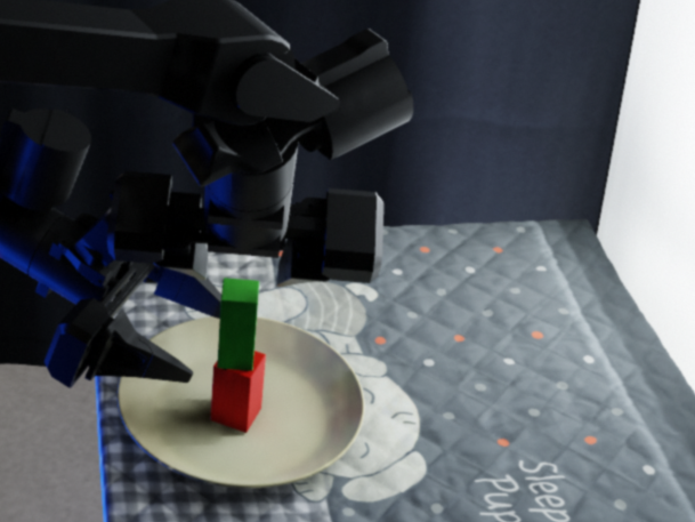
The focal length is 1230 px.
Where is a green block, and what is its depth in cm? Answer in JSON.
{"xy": [237, 313], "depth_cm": 92.2}
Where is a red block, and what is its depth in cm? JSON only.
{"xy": [236, 399], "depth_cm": 96.4}
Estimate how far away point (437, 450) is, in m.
0.968
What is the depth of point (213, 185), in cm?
76.9
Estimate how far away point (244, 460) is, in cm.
95.3
